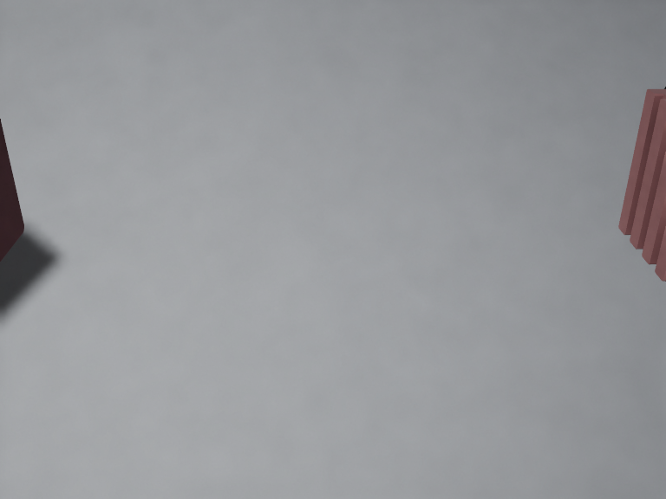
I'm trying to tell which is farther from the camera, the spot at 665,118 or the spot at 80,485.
spot at 80,485
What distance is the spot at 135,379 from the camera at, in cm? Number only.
85.8
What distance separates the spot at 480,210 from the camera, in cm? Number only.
93.2
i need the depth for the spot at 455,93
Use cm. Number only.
98.9
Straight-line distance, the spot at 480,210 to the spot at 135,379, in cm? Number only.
47.4
